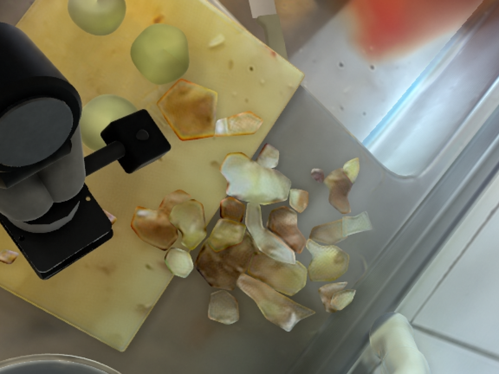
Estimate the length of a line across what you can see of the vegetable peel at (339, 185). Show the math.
Actual size: about 5.6 cm
Opposite edges: (334, 169), (347, 213)
Apparent size = sqrt((347 - 334)^2 + (213 - 169)^2) = 46 px
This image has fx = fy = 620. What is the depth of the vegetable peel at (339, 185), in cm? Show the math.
Depth = focal length * actual size / apparent size = 620 * 5.6 / 46 = 75.5 cm
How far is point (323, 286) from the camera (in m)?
0.743
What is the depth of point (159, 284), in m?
0.685
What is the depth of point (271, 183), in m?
0.716
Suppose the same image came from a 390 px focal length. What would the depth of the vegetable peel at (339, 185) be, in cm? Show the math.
Depth = focal length * actual size / apparent size = 390 * 5.6 / 46 = 47.5 cm
